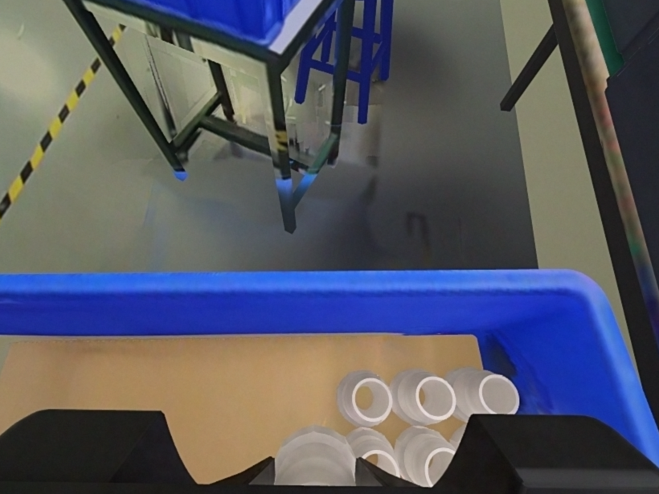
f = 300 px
Given the spot at pixel (417, 358) and the spot at pixel (236, 465), return the one farther from the camera.
Answer: spot at pixel (417, 358)
the camera and the white fitting at (432, 386) less than 9.9 cm apart? Reply YES or NO.
Answer: NO
The spot at pixel (555, 403): less than 41 cm from camera? Reply YES or NO.
Answer: YES
does the camera sit more than 31 cm from the spot at pixel (183, 291)
Reply YES or NO.
Answer: NO
What depth does the camera see the spot at pixel (141, 368) at in cm? No need to be exact.
Answer: 26
What's the straight distance from the white fitting at (432, 386) over to the spot at pixel (196, 372) in cm? No need to be exact.
Answer: 20
How far apart are the spot at pixel (141, 368) and the spot at pixel (555, 403) in real space, point to point in cm? No need to be exact.
Answer: 33
Guess how far the spot at pixel (196, 372) is from the lens. Measure in cm. No need to be exact.
Answer: 26
